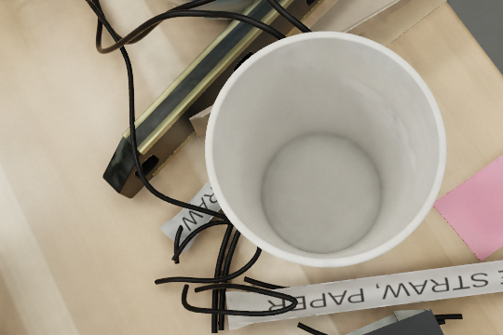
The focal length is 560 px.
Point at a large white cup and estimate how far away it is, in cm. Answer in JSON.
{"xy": [347, 132], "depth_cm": 33.8}
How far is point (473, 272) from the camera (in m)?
0.310
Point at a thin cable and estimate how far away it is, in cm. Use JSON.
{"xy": [132, 116], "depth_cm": 31.5}
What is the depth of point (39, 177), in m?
0.353
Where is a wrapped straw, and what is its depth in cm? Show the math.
Pixel: (345, 290)
Endpoints: (410, 271), (414, 302)
Size in pixels = sqrt((414 - 410)^2 + (302 - 271)^2) = 31 px
True size ≈ 1.7 cm
Distance from the camera = focal length * true size / size in pixels = 560 * 1.7 / 31 = 30.7 cm
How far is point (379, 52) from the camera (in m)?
0.240
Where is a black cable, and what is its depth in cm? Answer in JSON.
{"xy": [273, 30], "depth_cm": 26.6}
